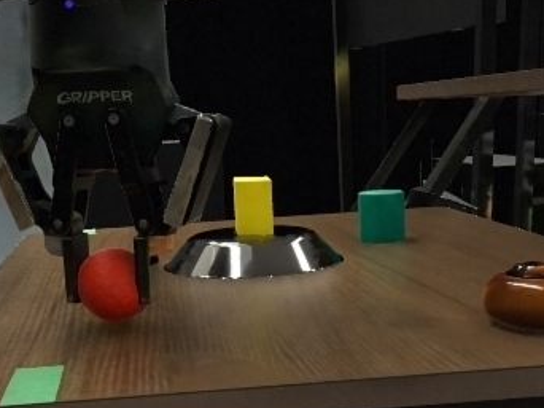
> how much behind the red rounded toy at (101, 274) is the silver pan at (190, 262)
182 millimeters.
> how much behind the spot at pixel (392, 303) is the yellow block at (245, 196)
146 millimeters.
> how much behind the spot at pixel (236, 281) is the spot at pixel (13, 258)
159 millimeters.
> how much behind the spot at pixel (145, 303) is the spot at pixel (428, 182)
562 millimeters.
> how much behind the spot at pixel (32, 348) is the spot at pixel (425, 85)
437 millimeters.
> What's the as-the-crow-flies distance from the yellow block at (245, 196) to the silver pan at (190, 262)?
64 millimeters.
